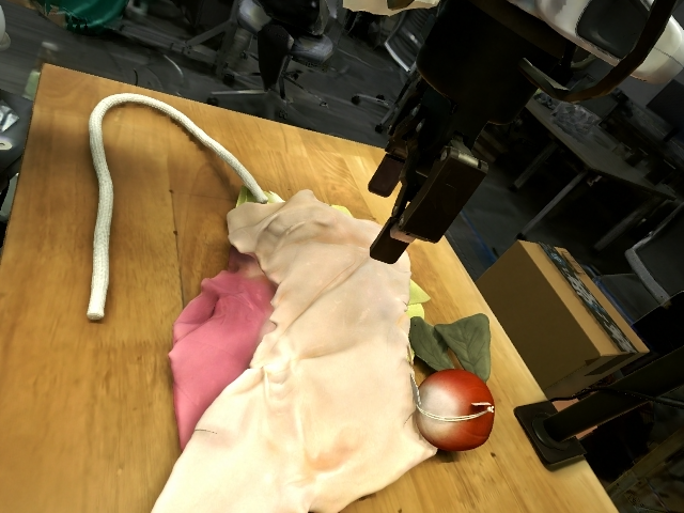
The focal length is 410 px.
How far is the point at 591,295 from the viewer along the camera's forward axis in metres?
1.004

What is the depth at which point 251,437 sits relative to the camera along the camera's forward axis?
12.21 inches

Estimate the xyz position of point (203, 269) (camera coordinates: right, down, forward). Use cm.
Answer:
(-14.7, 1.4, 43.6)

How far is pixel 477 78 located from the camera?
226mm

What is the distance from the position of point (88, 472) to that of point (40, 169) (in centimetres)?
31.4

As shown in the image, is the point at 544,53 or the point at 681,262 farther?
the point at 681,262

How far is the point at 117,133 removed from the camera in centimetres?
51.7

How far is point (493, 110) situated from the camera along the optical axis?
0.779 feet

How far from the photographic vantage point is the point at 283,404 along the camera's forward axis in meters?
0.341

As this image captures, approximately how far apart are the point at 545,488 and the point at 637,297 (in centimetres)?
162.5

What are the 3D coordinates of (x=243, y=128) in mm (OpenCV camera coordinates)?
(-158, -205, 657)

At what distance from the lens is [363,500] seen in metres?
0.350

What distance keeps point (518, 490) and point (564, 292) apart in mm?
651

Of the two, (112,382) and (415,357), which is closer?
(112,382)

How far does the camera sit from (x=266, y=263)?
1.431 ft

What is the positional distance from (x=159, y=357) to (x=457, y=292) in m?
0.430

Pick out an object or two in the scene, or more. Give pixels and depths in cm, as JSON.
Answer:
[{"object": "round red toy", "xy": [438, 414], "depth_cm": 37.9}, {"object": "white rope", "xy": [97, 279], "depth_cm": 35.8}, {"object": "pale pink cloth", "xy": [311, 403], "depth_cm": 34.6}]

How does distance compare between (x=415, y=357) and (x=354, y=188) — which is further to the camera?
(x=354, y=188)
